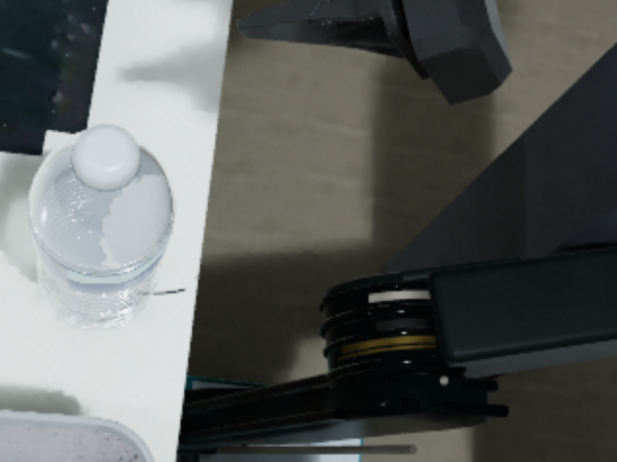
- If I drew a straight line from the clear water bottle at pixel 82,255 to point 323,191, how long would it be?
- 109.0cm
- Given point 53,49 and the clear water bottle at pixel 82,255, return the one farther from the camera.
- Point 53,49
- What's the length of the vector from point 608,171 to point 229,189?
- 75.8cm
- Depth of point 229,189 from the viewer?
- 149.9cm
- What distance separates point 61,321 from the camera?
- 58.9cm
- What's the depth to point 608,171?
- 82.8cm
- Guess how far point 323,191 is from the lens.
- 152.7cm
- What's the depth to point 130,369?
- 58.9cm
